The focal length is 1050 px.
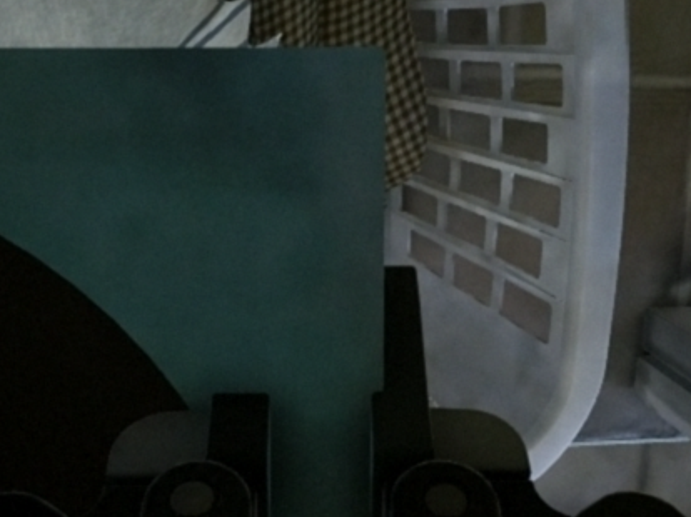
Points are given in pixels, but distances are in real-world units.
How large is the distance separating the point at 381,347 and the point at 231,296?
1.9 cm

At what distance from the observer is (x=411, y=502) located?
0.113 metres

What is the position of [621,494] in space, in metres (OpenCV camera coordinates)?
(0.030, 0.025, 0.115)

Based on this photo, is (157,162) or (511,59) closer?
(157,162)

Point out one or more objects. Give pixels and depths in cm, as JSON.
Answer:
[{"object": "white laundry basket", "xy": [571, 281], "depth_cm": 58.0}]

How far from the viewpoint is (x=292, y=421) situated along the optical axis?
5.09 inches

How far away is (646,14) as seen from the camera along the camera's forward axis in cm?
81.6

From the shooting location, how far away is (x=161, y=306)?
0.127 m

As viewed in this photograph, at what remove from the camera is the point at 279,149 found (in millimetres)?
124

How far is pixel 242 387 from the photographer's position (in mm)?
128

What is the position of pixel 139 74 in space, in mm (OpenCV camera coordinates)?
(-24, -22, 122)

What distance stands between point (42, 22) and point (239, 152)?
0.539 metres

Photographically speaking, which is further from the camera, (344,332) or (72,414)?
(72,414)

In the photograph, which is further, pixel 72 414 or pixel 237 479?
pixel 72 414

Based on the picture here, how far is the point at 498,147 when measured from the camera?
65.3 centimetres

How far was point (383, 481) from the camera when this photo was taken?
12.4cm

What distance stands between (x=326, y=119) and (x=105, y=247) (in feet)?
0.100

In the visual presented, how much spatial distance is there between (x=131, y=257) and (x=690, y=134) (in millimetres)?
788
